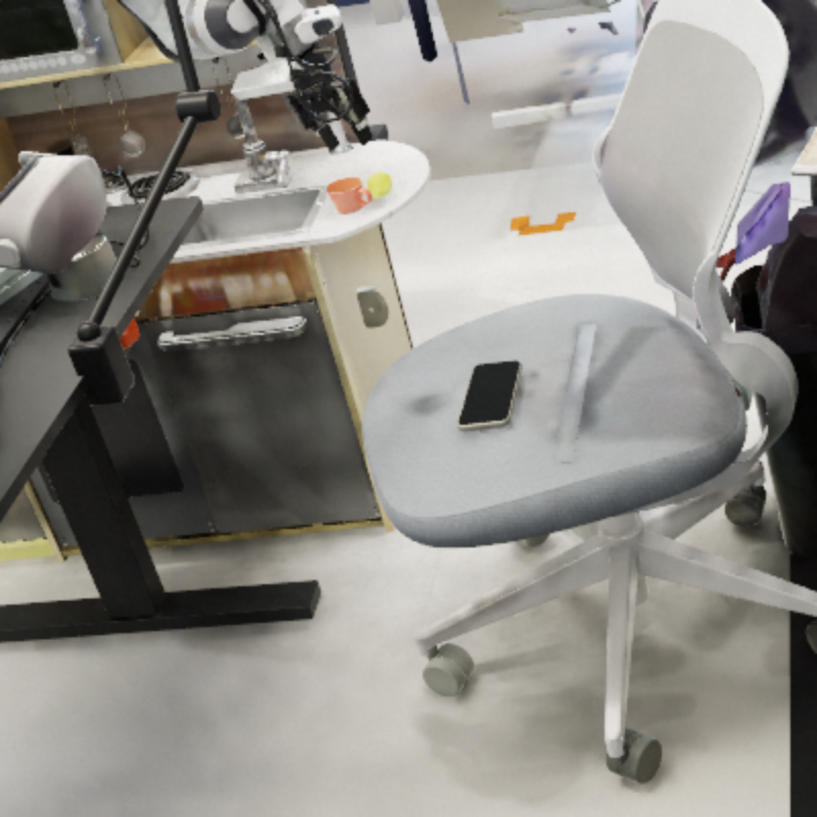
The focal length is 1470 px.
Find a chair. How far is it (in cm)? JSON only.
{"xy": [679, 423], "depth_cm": 184.1}
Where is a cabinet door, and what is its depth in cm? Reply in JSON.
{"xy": [248, 466], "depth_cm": 249.9}
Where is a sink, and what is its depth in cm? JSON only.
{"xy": [221, 217], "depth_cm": 246.4}
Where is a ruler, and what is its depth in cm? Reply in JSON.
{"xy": [572, 413], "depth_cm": 189.5}
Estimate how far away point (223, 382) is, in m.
2.411
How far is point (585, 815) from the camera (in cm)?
192.2
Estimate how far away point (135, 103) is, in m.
2.572
